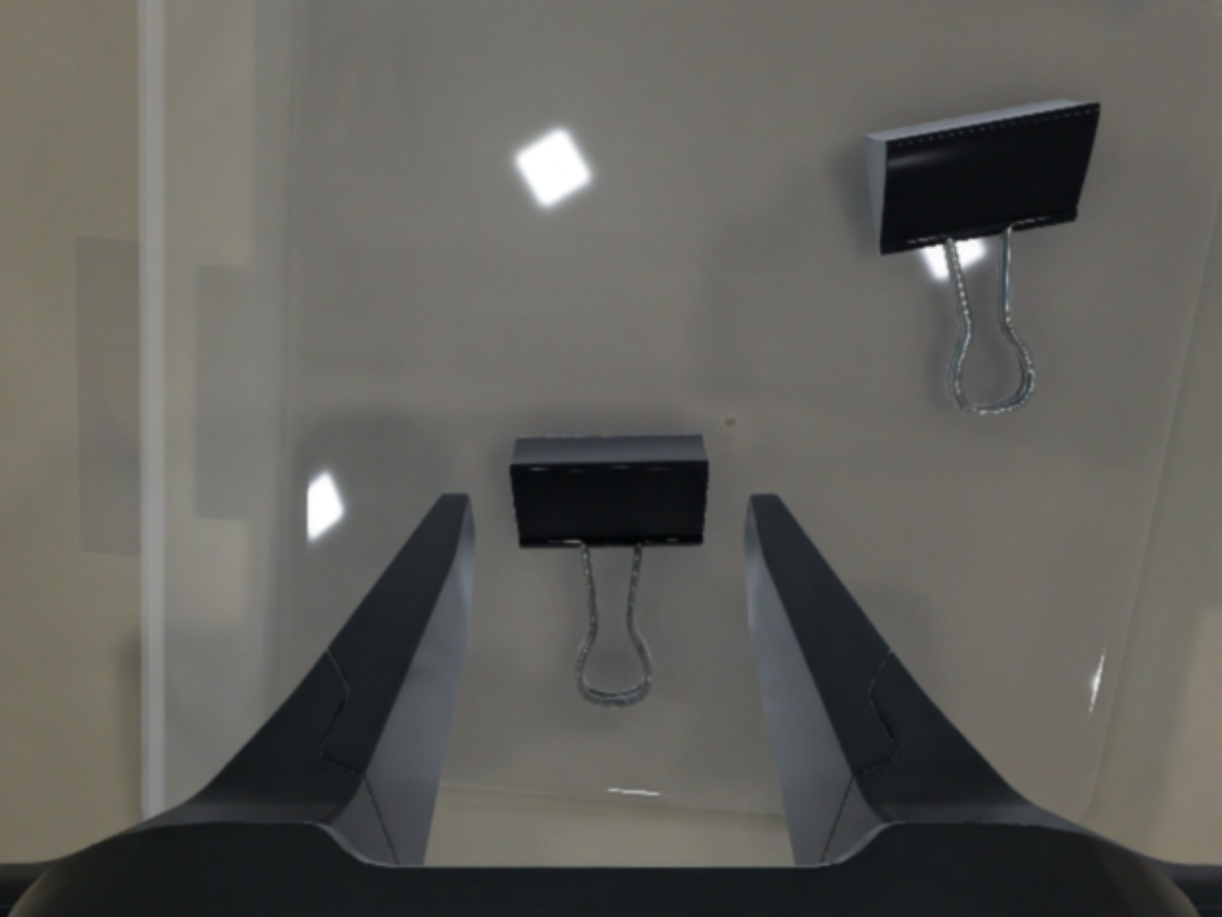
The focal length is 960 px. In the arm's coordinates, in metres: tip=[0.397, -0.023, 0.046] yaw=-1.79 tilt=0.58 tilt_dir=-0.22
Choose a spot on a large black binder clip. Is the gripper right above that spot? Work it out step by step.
Large black binder clip: pixel (1020, 146)
Going straight down, the gripper lands at: (609, 498)
Gap right in the picture ≈ 0.063 m
Gap up in the picture ≈ 0.055 m
Picture right, in the arm's axes = (cos(yaw), sin(yaw)) = (cos(-1.79), sin(-1.79)) = (-0.217, -0.976)
Picture up, in the arm's axes = (-sin(yaw), cos(yaw)) = (0.976, -0.217)
Move = gap right × picture right + gap up × picture up = 0.063 × (-0.217, -0.976) + 0.055 × (0.976, -0.217) = (0.040, -0.073) m
Goal = tip + move = (0.397, -0.023) + (0.040, -0.073) = (0.437, -0.096) m
Distance to move = √(0.040² + (-0.073)²) = 0.083 m
Lined up (within 0.02 m)? 0.083 ≥ 0.02, so no
